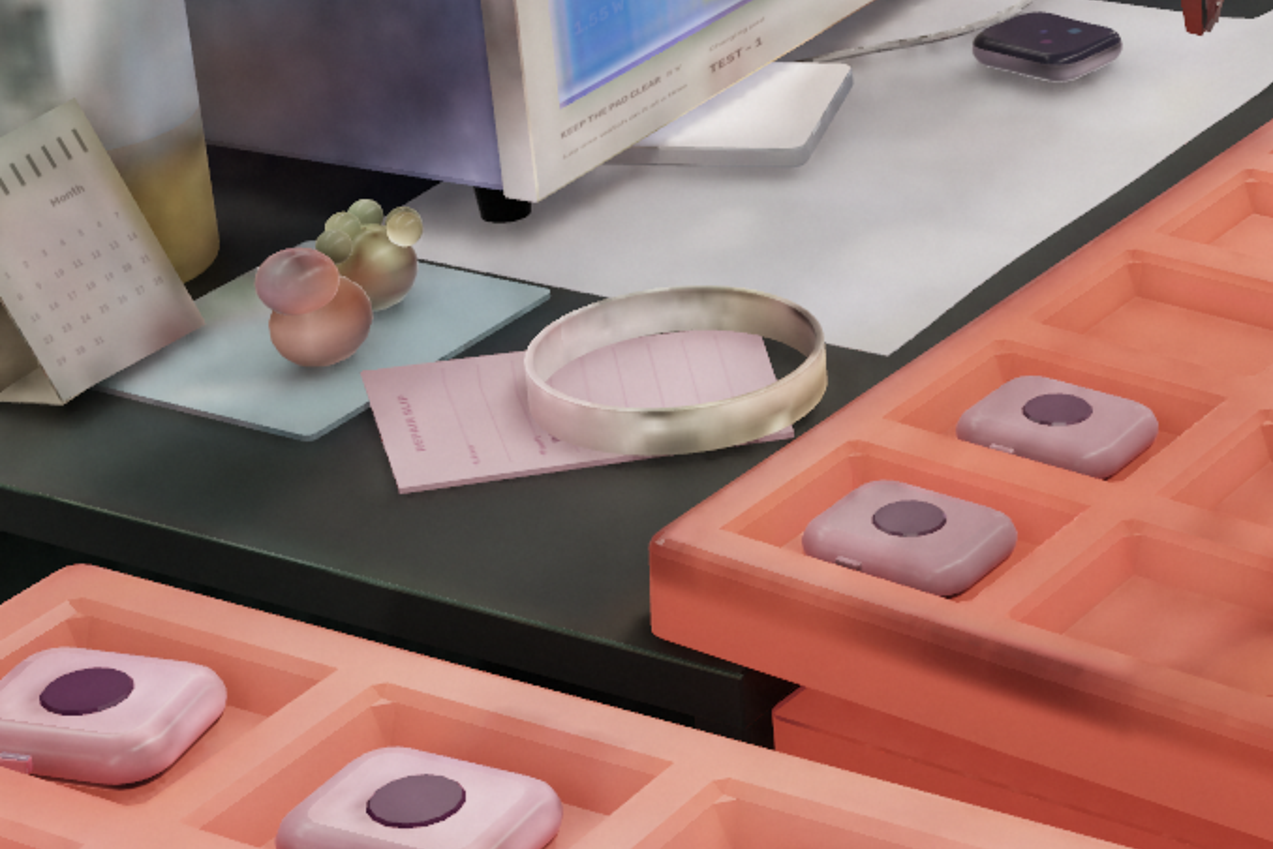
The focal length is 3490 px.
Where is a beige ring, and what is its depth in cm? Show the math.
Position in the image: (549, 355)
Opposite edges: (527, 385), (825, 355)
Size in the image = sqrt((825 - 527)^2 + (385 - 355)^2) = 300 px
True size: about 8.1 cm
Distance = focal length * true size / size in the image = 3490 * 8.1 / 300 = 94.2 cm
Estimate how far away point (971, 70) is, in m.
1.207
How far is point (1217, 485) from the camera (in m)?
0.869
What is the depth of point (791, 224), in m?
1.085
